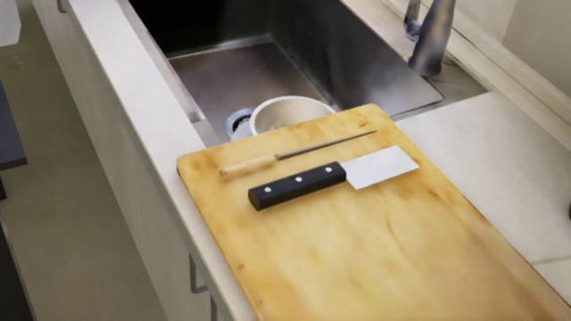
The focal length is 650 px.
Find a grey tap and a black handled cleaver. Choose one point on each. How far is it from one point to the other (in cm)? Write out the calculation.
Grey tap: pixel (437, 20), depth ≈ 95.3 cm
Black handled cleaver: pixel (366, 176), depth ≈ 78.0 cm
Gap across the image ≈ 25.9 cm
Depth gap = 95.3 - 78.0 = 17.3 cm
Distance = √(gap across the image² + depth gap²) = √(25.9² + 17.3²) = 31.1 cm
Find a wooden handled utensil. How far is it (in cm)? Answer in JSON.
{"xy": [248, 166], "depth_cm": 77.9}
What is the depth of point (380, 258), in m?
0.703
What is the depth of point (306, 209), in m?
0.748
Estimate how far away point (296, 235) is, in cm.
71.7
